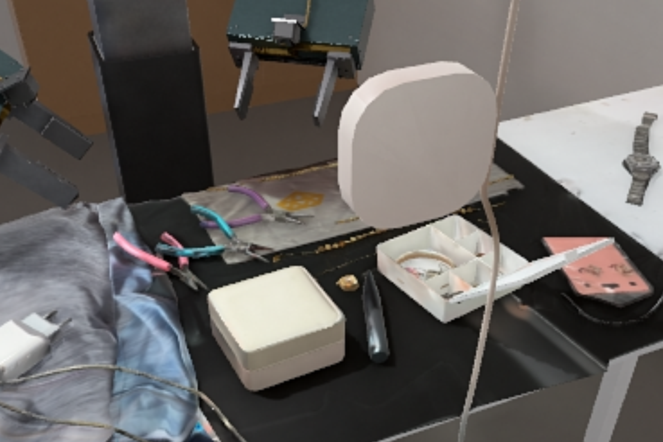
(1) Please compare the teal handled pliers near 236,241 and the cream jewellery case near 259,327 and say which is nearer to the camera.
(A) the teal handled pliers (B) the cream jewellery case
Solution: B
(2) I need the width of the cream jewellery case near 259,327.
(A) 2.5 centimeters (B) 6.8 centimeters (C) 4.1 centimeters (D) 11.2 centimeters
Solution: D
